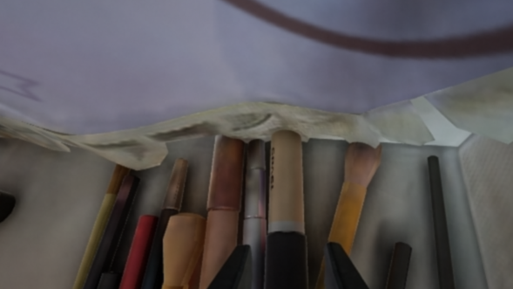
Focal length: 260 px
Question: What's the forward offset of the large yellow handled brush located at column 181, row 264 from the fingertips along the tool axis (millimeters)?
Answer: 11 millimeters from the fingertips.

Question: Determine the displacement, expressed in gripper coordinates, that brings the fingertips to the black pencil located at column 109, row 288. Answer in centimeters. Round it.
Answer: Move the gripper 8 centimeters to the left, 3 centimeters down and 1 centimeter forward.

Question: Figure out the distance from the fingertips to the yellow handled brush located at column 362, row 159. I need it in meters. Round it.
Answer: I'd put it at 0.06 meters.

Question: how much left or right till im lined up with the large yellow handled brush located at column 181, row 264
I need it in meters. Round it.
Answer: Should be 0.05 meters to the left.

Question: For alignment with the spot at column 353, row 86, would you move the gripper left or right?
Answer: Looks like right.

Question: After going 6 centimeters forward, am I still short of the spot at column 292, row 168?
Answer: No.

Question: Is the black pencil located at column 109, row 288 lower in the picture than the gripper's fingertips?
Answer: Yes.

